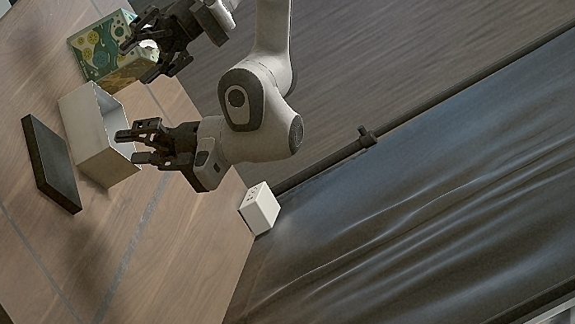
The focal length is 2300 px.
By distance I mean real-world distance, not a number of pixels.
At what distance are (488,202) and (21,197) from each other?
2.852 ft

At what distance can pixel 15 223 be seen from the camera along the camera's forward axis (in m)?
3.823

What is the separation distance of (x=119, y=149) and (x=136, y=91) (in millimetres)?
432

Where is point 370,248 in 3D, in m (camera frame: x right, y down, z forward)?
(0.157, 0.164, 4.352)

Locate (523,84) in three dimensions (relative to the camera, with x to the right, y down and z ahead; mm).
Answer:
(492, -161, 4802)

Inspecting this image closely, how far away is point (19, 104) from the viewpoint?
4.110 meters

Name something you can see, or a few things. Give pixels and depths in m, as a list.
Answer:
- white power outlet box [262,201]: 4.956 m

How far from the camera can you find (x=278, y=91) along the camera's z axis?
3996 millimetres

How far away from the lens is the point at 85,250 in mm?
4042

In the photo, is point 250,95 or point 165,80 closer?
point 250,95

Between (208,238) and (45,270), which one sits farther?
(208,238)

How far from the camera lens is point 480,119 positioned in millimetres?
4738

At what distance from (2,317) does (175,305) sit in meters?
0.731

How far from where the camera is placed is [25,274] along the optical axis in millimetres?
3753

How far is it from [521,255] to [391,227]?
56.8 centimetres

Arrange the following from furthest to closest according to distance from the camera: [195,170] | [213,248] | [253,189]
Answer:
[253,189] > [213,248] > [195,170]

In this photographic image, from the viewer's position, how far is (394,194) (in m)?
4.615

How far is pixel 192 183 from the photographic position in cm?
403.3
